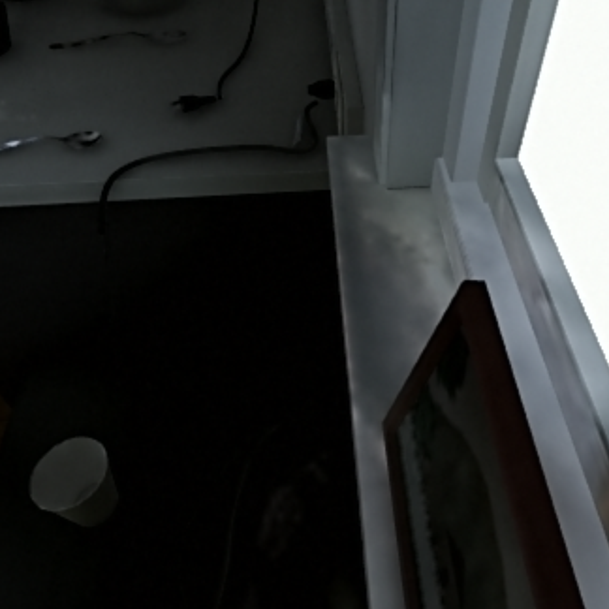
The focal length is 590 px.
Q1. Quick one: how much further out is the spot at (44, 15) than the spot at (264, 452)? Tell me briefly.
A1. Roughly 29.4 centimeters farther from the camera.

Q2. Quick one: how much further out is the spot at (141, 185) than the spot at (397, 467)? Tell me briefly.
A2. Roughly 42.3 centimeters farther from the camera.

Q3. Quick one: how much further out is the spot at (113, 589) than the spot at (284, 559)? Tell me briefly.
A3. Roughly 24.3 centimeters farther from the camera.

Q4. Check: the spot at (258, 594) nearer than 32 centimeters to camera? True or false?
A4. False

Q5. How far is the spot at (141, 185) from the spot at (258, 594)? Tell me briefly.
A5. Estimated: 48.1 centimeters.

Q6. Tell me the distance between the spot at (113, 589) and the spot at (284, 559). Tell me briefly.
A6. Approximately 34.2 centimeters.

